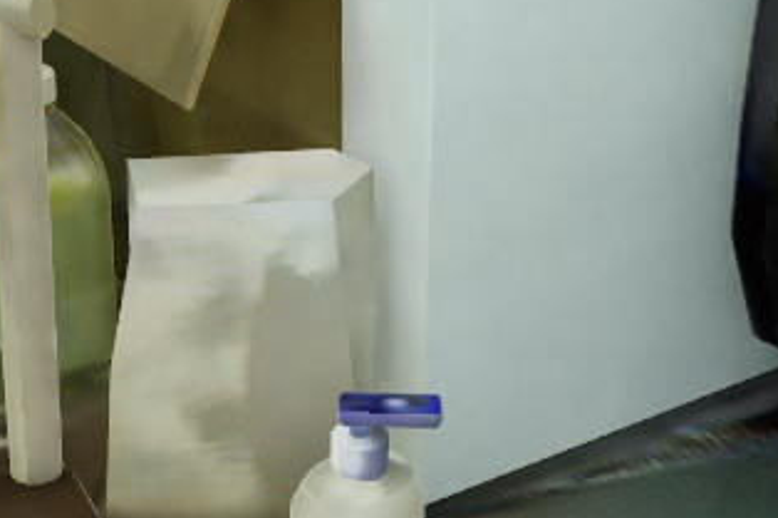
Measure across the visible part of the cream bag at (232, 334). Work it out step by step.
Physical span: about 15.1 cm
Edges: (116, 332), (378, 337)
Span in pixels = sqrt((378 - 116)^2 + (337 - 332)^2) = 262 px
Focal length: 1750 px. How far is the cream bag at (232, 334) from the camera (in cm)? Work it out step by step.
Distance from the camera = focal length * physical span / span in pixels = 1750 * 15.1 / 262 = 100.9 cm
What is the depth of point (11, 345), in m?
0.840
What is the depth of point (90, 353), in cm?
117.6
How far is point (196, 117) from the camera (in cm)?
123.3
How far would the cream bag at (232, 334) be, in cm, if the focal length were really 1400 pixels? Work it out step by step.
Distance from the camera = focal length * physical span / span in pixels = 1400 * 15.1 / 262 = 80.7 cm
